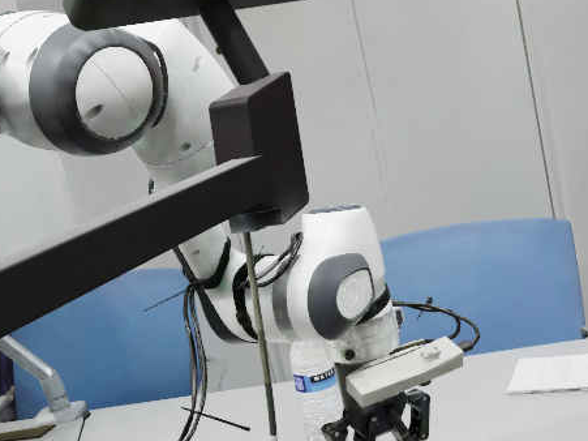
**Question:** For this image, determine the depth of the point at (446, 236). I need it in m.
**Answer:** ~2.01m

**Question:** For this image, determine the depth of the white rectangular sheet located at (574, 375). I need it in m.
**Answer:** ~1.53m

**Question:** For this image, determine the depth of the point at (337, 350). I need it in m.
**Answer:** ~1.14m

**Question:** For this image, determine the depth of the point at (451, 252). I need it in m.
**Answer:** ~2.00m

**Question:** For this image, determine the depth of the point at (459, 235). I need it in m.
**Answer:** ~2.00m

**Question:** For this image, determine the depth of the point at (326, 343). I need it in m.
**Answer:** ~1.15m

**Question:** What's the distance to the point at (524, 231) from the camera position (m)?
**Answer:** ~1.93m

